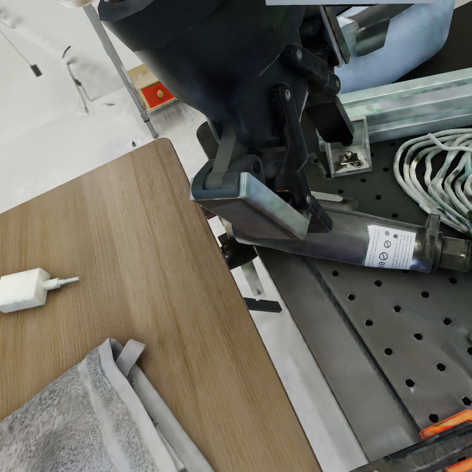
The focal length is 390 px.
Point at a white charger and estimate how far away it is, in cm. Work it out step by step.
Position in the image: (21, 289)
Edge pixels: (34, 269), (42, 304)
Apparent size = √((42 − 34)² + (304 − 269)²) = 36 px
Real size ≈ 4.0 cm
Depth = focal length × real size ÷ apparent size = 390 × 4.0 ÷ 36 = 43.3 cm
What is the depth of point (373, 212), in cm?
36.0
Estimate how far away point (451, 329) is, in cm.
28.9
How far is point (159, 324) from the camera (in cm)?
36.8
